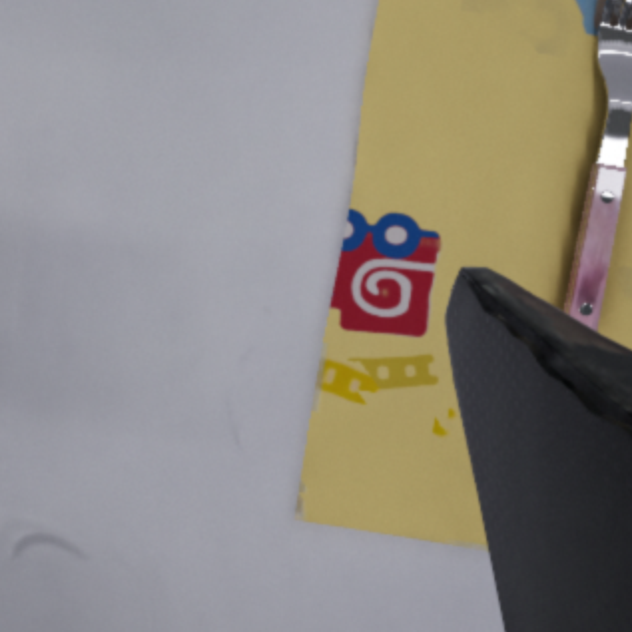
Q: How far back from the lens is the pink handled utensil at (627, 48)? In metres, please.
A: Estimated at 0.360 m.
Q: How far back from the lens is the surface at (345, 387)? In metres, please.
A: Estimated at 0.370 m.
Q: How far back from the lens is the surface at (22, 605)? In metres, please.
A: Estimated at 0.371 m.
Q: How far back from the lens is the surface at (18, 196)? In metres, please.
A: Estimated at 0.348 m.
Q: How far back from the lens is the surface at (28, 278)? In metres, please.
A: Estimated at 0.353 m.
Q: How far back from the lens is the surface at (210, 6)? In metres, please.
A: Estimated at 0.345 m.
